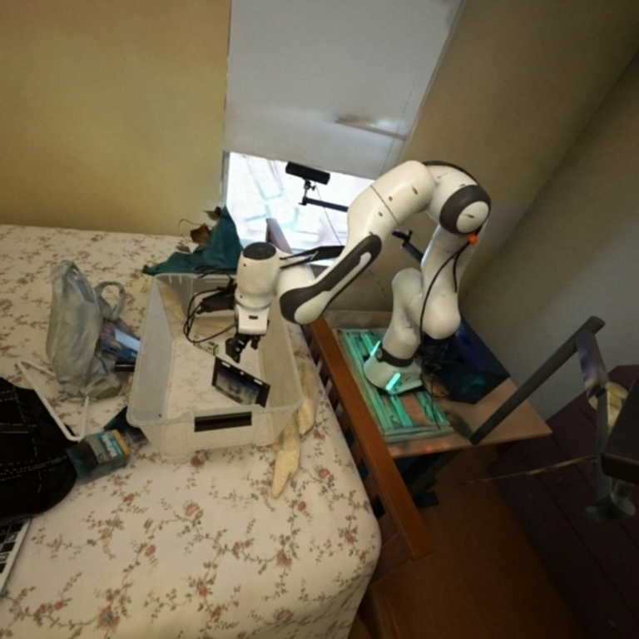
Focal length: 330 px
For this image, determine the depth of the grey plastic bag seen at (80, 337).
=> 867 mm
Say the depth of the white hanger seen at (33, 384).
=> 886 mm
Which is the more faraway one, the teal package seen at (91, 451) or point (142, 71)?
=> point (142, 71)
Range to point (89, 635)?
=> 612 mm
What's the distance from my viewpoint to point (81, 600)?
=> 640 mm
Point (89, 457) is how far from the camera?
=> 785 mm
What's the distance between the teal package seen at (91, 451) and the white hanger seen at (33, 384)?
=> 283 mm
